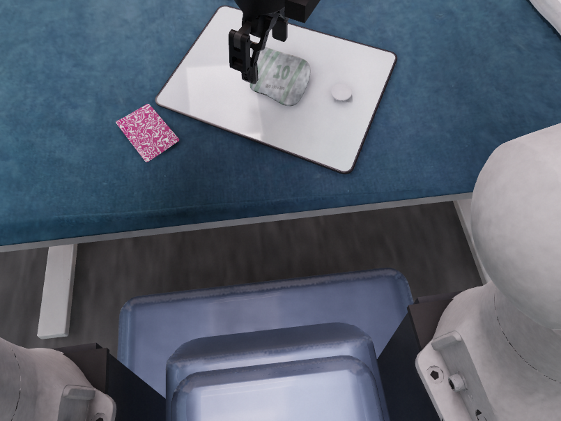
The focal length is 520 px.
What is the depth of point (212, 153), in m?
0.704
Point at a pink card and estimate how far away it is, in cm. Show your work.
Position in the image: (145, 128)
Endpoints: (131, 143), (162, 119)
Size in pixels = sqrt((162 - 131)^2 + (143 - 119)^2) = 39 px
Real size: about 5.5 cm
Depth = focal length * real size / size in pixels = 520 * 5.5 / 39 = 73.3 cm
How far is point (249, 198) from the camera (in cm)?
66.1
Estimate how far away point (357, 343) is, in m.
0.599
